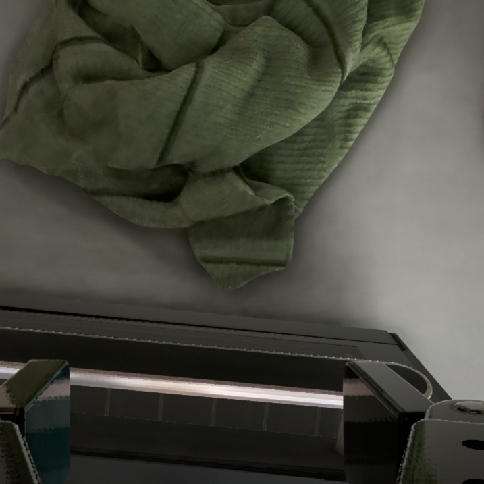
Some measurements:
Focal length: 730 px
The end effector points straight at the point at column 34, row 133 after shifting 4 inches to the left and 3 inches up.
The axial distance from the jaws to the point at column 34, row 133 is 11 inches.
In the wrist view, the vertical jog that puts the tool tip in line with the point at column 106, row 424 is 2 inches down.
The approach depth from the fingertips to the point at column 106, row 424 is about 6 inches.
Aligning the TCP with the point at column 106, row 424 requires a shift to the left.
